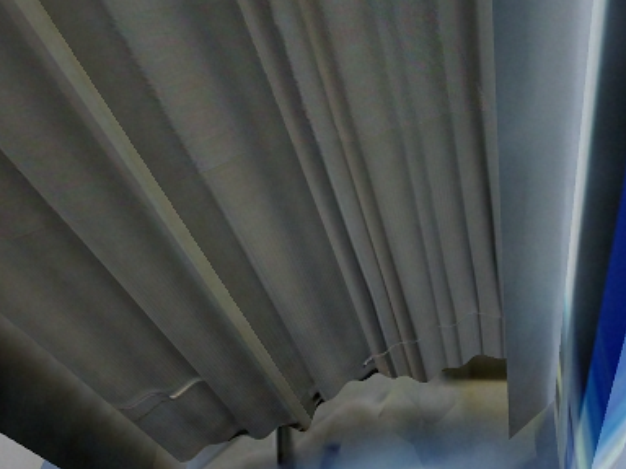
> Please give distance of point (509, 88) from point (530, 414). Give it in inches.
27.7
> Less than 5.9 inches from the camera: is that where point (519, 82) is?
no
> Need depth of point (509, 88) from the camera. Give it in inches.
14.0
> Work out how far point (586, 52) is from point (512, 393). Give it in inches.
22.6
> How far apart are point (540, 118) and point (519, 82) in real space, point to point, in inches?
2.4
